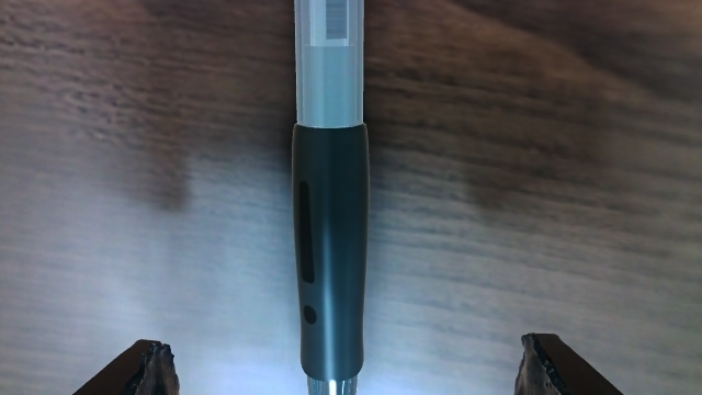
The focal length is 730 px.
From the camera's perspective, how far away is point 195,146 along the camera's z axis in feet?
0.383

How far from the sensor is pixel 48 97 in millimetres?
115

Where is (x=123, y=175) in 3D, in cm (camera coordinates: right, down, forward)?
(-3.7, -0.4, 11.8)

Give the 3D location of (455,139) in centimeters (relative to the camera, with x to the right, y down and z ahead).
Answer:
(1.7, -0.9, 11.6)

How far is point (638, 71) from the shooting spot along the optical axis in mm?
113

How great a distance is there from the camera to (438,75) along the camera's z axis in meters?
0.113

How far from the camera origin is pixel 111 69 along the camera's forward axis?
0.372ft

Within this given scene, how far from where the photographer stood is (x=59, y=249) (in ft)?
0.399

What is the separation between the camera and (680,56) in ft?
0.369

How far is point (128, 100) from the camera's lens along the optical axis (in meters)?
0.115

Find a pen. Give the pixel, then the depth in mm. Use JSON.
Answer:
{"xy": [327, 58], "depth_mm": 102}

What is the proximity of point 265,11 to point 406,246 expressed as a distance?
4.4 centimetres

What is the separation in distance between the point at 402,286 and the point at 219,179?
3.5cm

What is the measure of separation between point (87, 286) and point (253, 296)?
2.8 centimetres
